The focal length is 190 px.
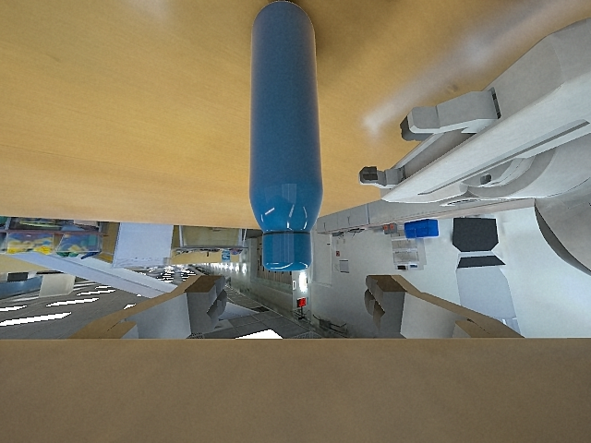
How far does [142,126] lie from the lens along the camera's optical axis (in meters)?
0.330

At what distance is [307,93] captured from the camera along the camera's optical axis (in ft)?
0.526

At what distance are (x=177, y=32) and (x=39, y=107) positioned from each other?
0.928 feet

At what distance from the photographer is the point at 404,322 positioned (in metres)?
0.072

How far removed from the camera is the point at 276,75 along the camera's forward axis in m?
0.156

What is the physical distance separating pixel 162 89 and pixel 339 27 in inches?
9.52

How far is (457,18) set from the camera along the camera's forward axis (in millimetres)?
189

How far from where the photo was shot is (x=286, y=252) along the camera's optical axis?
14.3 centimetres

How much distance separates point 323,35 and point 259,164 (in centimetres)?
17.3

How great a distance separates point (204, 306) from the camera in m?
0.072

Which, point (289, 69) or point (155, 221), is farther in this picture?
point (155, 221)

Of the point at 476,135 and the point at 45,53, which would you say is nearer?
the point at 476,135

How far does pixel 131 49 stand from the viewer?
0.208 meters

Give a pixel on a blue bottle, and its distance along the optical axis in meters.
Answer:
(283,160), 0.142 meters

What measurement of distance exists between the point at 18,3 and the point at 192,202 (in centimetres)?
65.7

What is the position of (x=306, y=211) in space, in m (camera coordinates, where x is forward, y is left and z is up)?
(0.146, -0.008, 0.008)

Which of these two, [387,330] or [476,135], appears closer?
[387,330]

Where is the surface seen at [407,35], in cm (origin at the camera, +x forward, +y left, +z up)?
(20.2, -12.2, 20.2)
